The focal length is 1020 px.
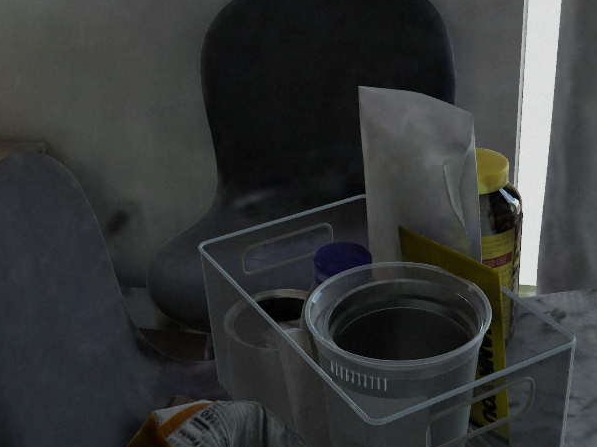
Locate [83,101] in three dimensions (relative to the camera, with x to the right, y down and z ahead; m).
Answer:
(-0.424, -0.240, 1.999)

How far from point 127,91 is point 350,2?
53.4cm

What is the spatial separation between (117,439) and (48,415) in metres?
0.135

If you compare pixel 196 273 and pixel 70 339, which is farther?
pixel 196 273

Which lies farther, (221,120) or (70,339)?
(221,120)

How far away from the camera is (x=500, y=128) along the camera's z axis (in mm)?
1828

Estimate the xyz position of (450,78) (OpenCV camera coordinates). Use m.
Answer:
(0.247, -0.236, 1.650)

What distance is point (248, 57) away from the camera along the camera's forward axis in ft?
5.565

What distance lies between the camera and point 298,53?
168.7 centimetres

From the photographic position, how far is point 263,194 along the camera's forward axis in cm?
172.4

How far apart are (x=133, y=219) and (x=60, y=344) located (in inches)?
38.64

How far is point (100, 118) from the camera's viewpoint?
2.009 m

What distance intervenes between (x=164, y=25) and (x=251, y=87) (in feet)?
0.907

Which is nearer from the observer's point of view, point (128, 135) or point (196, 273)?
point (196, 273)

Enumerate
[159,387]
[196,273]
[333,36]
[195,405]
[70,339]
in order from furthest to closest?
[333,36]
[196,273]
[159,387]
[70,339]
[195,405]

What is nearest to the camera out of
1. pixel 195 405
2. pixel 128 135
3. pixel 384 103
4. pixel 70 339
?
pixel 195 405

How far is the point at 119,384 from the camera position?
1250 millimetres

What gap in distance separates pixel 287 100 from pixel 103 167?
520 mm

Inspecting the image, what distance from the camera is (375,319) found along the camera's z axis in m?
0.682

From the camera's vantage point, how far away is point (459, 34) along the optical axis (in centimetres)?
176.4

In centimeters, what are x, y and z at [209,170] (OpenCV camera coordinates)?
(-17.6, -10.5, 200.8)

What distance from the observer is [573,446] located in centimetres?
71.9

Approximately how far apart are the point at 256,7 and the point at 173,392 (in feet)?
2.240
